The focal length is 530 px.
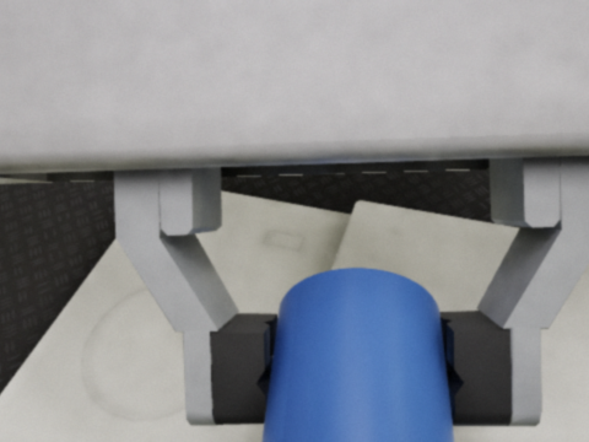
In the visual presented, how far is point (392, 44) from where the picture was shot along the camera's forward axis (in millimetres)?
79

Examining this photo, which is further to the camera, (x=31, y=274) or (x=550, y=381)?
(x=31, y=274)

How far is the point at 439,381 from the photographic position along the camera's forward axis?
87 mm

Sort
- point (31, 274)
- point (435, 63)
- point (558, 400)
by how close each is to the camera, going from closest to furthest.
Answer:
point (435, 63) → point (558, 400) → point (31, 274)

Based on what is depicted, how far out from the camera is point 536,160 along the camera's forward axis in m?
0.09

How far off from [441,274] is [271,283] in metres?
0.07

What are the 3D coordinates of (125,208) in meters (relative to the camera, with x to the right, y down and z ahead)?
(-0.029, -0.002, 0.092)

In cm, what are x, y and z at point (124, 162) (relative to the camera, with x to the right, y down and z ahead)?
(-2.8, -0.9, 8.7)

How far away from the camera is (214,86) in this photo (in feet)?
0.27

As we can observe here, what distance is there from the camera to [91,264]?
261mm

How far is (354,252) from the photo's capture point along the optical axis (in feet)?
0.74

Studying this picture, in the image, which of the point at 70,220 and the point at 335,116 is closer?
the point at 335,116

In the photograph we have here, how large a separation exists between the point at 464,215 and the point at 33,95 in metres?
0.22

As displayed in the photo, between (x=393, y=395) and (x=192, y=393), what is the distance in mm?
36

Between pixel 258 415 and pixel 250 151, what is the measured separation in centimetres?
4.6

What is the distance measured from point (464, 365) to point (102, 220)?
234 millimetres

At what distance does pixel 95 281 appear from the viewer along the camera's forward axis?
9.62 inches

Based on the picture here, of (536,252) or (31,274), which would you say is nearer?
(536,252)

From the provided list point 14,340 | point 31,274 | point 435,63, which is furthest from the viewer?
point 31,274

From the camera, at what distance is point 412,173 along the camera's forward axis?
286 millimetres

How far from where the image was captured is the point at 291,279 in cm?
23.5

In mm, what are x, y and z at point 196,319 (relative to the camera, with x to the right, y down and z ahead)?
(-17, 17, 93)

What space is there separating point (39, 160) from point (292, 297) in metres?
0.05
